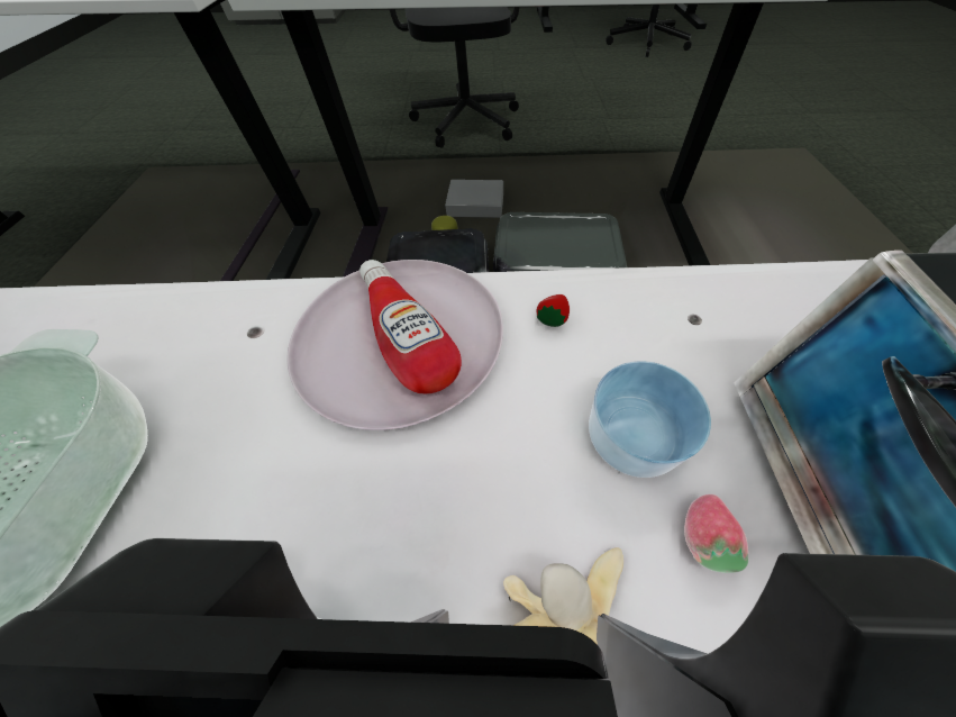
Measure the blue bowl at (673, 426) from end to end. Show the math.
Actual size ≈ 12.0 cm
Endpoints: (596, 449), (694, 384)
Size in pixels = √((694 - 596)² + (449 - 384)²) = 118 px
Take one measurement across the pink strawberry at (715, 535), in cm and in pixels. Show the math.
Actual size ≈ 4.7 cm
Endpoints: (689, 549), (739, 524)
Size in pixels = √((739 - 689)² + (549 - 524)²) = 56 px
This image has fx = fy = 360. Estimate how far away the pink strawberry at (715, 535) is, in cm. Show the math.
Depth = focal length × actual size / size in pixels = 360 × 4.7 / 56 = 30.2 cm
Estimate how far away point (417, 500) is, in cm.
36.9
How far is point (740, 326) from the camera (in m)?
0.50
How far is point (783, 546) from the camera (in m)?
0.34
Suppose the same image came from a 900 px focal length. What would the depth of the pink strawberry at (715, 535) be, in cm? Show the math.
Depth = focal length × actual size / size in pixels = 900 × 4.7 / 56 = 75.5 cm
